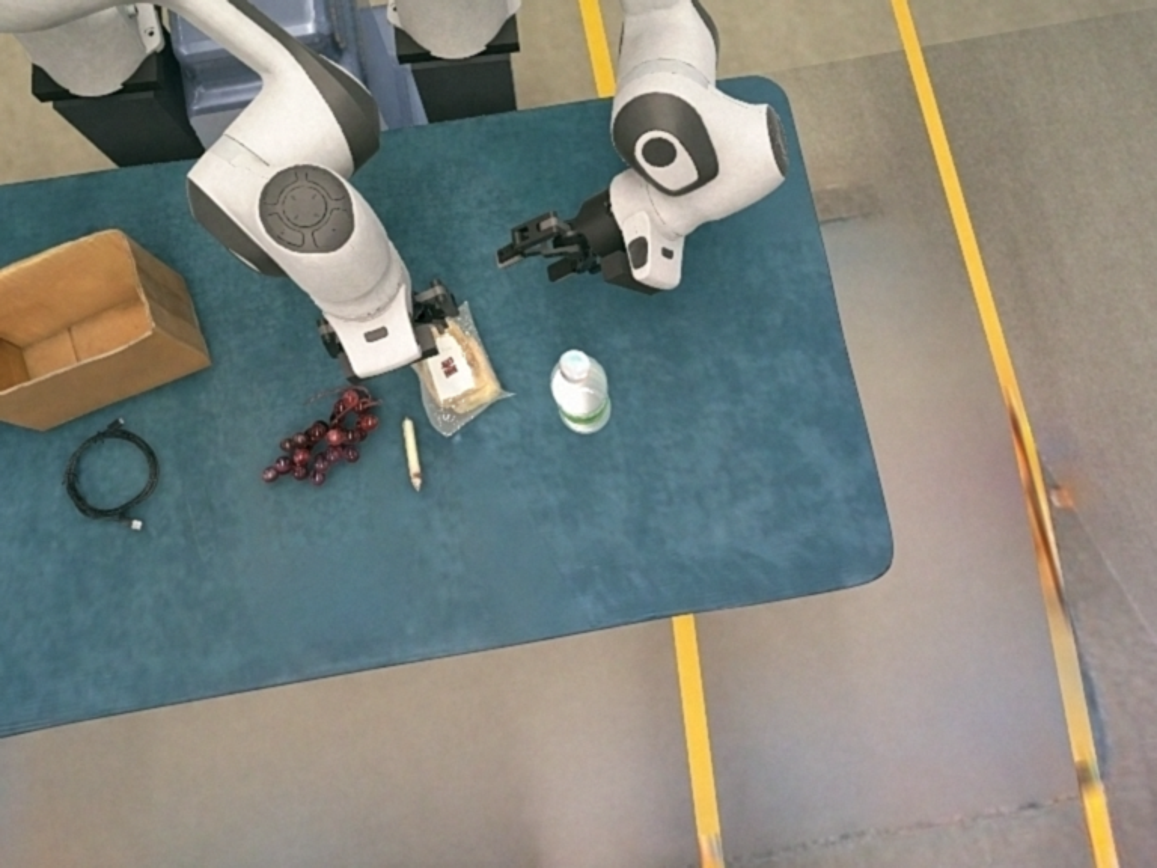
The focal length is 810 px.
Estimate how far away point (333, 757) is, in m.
1.69
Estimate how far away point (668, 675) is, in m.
1.71
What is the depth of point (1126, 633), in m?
1.73
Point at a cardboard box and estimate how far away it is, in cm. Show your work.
Location: (121, 300)
Opposite edges: (53, 247), (112, 403)
Size in the image = sqrt((112 - 53)**2 + (403 - 247)**2) = 167 px
Actual size ~ 20.6 cm
Distance from the camera = focal length * actual size / size in the image = 810 * 20.6 / 167 = 99.9 cm
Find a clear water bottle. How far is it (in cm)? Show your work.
Location: (580, 400)
Opposite edges: (556, 402), (607, 390)
Size in the image = sqrt((607 - 556)**2 + (402 - 390)**2) = 52 px
Actual size ~ 5.8 cm
Distance from the camera = focal length * actual size / size in the image = 810 * 5.8 / 52 = 90.3 cm
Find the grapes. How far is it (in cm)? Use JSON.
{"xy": [363, 427], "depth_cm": 100.6}
